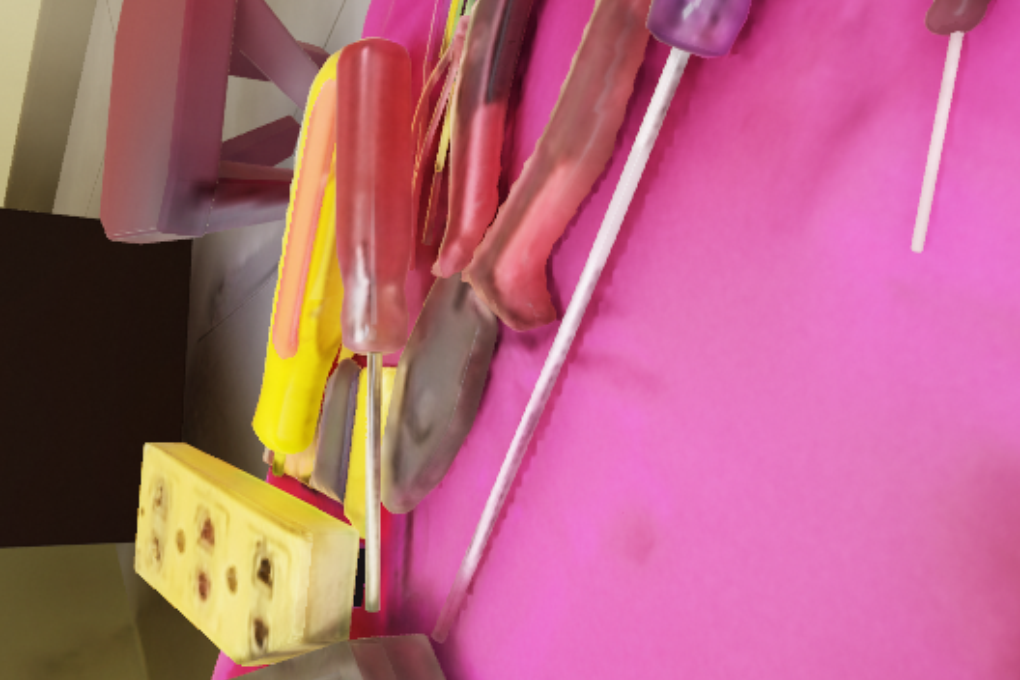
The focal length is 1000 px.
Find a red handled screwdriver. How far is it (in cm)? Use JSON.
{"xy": [377, 219], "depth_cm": 23.0}
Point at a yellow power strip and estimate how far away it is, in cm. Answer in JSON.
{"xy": [194, 549], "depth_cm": 29.3}
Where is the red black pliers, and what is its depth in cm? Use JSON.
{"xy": [615, 33], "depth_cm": 19.1}
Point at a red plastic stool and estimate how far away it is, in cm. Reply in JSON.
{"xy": [155, 60], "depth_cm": 92.0}
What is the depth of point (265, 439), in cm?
29.6
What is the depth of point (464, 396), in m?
0.226
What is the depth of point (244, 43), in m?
0.904
